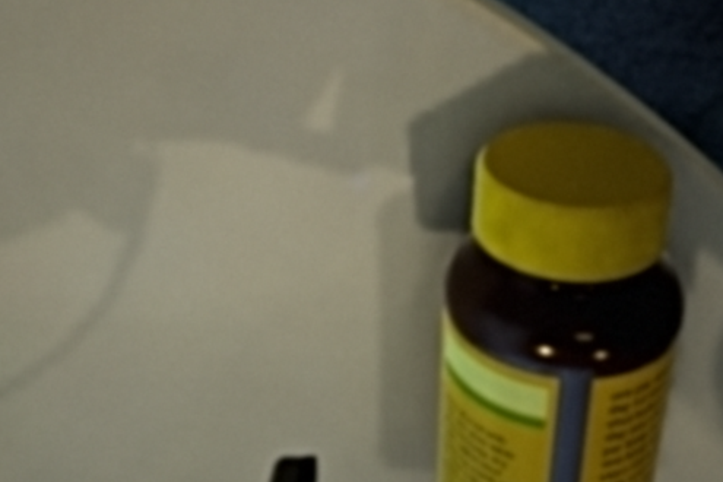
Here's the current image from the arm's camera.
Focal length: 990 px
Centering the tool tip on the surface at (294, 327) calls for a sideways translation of 2.2in to the left.
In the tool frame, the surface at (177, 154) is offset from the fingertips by 3.2in to the left, 1.7in up and 2.6in forward.
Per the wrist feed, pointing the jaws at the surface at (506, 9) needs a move up.
